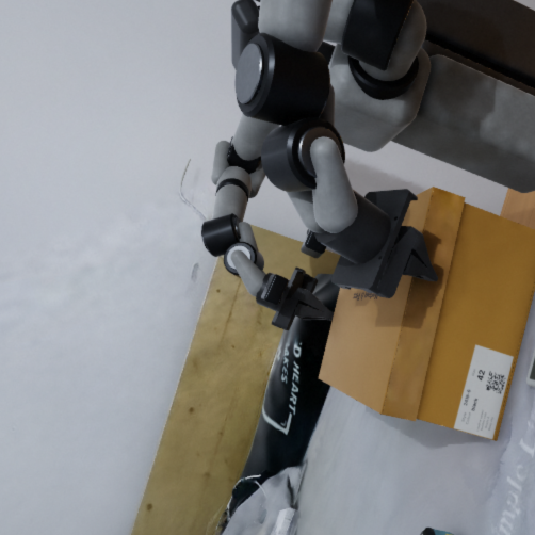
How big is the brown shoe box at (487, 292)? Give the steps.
Actual size ≈ 24.5 cm
Opposite edges: (453, 429), (506, 218)
Apparent size = sqrt((506 - 453)^2 + (429 - 218)^2) = 218 px
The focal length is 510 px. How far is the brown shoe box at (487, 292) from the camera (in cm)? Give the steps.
Distance = focal length * actual size / apparent size = 510 * 24.5 / 218 = 57.3 cm
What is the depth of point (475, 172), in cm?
87.2
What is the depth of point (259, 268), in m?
0.868
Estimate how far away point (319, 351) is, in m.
1.371
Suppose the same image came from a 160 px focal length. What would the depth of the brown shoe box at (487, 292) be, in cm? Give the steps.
Distance = focal length * actual size / apparent size = 160 * 24.5 / 218 = 18.0 cm
